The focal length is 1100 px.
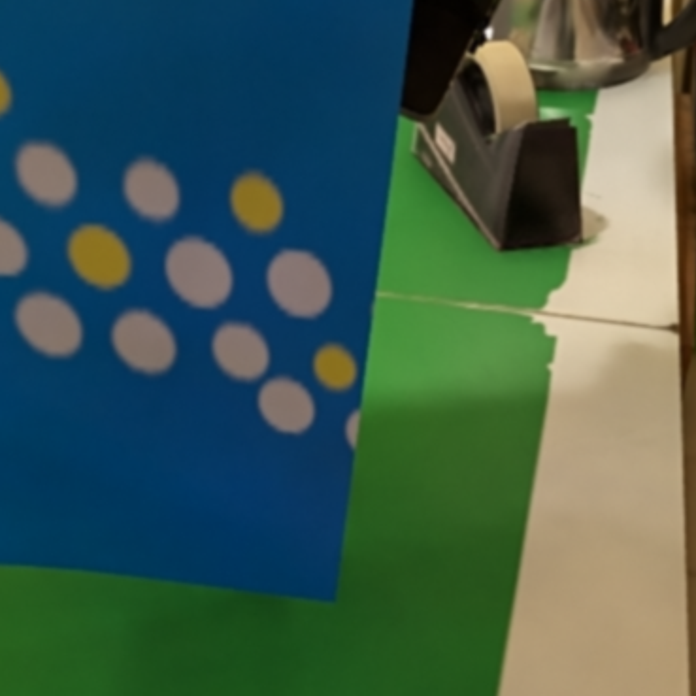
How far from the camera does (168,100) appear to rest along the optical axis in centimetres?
24.0

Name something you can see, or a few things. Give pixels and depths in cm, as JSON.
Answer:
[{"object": "black tape dispenser", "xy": [497, 182], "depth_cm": 64.2}]

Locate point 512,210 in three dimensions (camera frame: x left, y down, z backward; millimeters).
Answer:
(-93, -79, -632)

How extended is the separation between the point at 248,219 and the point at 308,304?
0.03m

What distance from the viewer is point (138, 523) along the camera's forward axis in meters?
0.33

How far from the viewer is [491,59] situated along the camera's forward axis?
2.120 feet

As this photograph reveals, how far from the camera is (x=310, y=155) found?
0.25 metres

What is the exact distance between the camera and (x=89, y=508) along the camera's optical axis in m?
0.32

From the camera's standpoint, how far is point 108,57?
232mm

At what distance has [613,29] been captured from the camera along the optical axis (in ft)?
2.83

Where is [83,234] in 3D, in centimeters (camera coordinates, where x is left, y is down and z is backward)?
(6.4, -2.7, -26.1)

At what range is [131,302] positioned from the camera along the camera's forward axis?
0.904ft

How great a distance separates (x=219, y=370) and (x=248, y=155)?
2.58 inches
